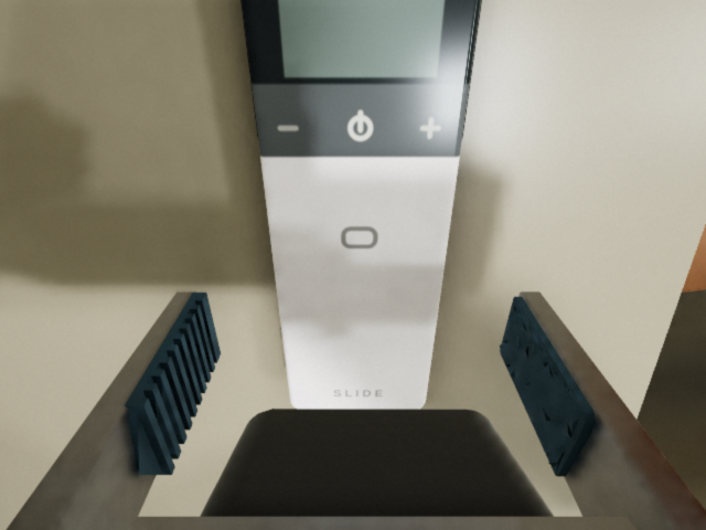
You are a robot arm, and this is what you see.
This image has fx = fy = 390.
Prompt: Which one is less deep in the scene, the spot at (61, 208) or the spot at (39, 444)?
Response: the spot at (61, 208)

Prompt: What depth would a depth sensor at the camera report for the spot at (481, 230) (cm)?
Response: 14.2 cm

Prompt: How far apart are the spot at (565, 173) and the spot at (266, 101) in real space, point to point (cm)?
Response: 9.8 cm

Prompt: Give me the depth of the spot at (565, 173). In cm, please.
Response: 13.1 cm

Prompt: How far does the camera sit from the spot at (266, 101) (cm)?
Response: 10.1 cm

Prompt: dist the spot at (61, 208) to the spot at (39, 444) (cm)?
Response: 14.7 cm

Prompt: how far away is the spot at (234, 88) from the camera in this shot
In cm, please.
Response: 11.8 cm

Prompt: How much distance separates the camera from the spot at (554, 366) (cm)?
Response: 9.2 cm

